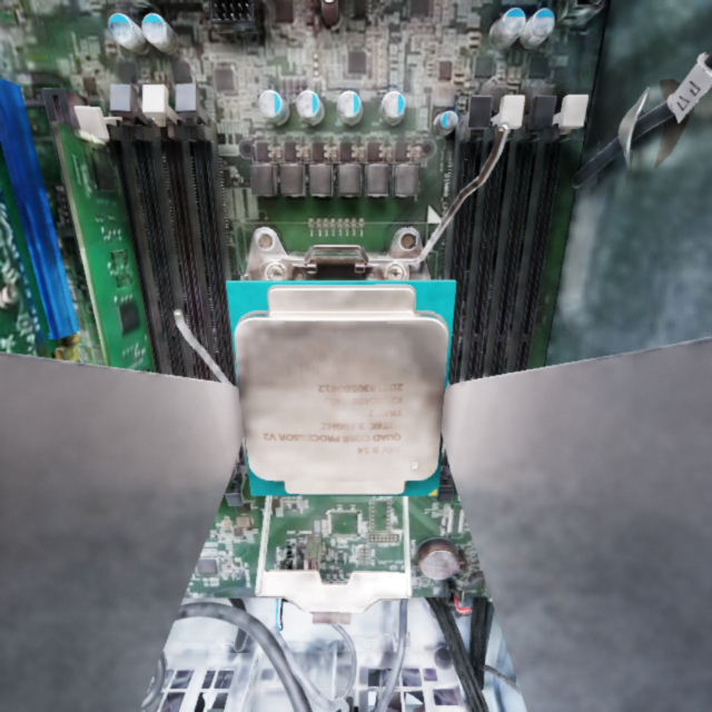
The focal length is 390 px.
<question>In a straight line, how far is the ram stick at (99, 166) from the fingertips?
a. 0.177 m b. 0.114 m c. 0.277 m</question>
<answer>b</answer>
